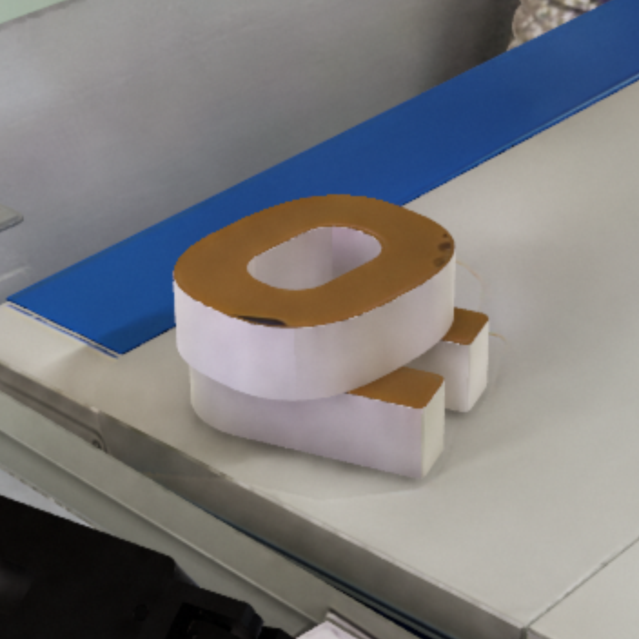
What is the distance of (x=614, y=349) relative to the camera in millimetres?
1489

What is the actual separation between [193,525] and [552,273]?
1.682 ft

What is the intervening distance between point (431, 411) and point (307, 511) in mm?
105

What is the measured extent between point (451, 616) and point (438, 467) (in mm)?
138

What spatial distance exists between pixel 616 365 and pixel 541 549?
0.24m

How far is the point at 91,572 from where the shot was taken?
63.4 cm

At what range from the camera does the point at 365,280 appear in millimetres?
1339

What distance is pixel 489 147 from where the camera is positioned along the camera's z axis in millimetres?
1797

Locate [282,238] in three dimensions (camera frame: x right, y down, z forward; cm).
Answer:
(-2.6, -5.6, 139.1)

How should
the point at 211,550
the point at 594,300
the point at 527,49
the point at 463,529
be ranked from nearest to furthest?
the point at 211,550 → the point at 463,529 → the point at 594,300 → the point at 527,49

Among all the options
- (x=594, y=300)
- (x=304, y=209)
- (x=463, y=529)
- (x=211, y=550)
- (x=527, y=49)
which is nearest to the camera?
(x=211, y=550)

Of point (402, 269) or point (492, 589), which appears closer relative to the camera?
point (492, 589)

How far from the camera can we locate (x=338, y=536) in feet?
4.21

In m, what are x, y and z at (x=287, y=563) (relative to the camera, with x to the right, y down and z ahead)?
(-0.018, 0.138, 1.132)

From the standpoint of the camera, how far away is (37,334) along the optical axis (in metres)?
1.50

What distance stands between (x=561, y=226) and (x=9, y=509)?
1063 millimetres

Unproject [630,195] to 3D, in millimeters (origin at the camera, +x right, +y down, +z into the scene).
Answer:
(268, -107, 1719)

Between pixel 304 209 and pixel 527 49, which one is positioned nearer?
pixel 304 209

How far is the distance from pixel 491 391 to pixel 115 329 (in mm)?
288

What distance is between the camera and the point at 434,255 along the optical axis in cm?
137.2

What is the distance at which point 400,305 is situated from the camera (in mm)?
1324

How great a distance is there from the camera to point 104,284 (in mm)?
1568

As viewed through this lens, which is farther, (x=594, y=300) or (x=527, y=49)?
(x=527, y=49)
